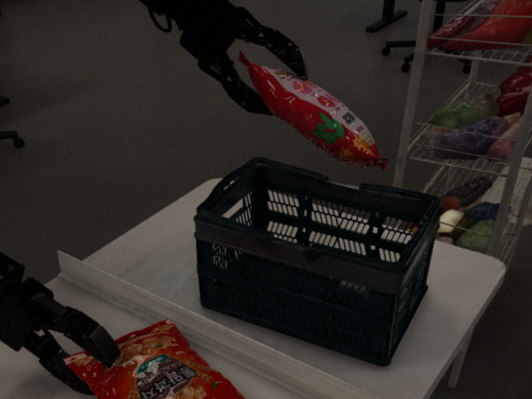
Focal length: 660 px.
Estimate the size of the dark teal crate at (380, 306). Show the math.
Real size ≈ 35.9 cm
Edges: (194, 233), (427, 285)
Size in the image = √((427 − 194)² + (285 − 233)²) = 239 px
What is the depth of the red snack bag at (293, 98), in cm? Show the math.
Real size ≈ 22.6 cm
Edges: (238, 58), (387, 167)
Size in the image = √((387 − 238)² + (167 − 58)²) = 185 px
Distance from the camera = focal length × real size ÷ size in the image = 660 × 22.6 ÷ 185 = 80.6 cm
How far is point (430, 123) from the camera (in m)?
1.722
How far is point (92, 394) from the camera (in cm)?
86.0
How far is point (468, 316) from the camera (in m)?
0.969
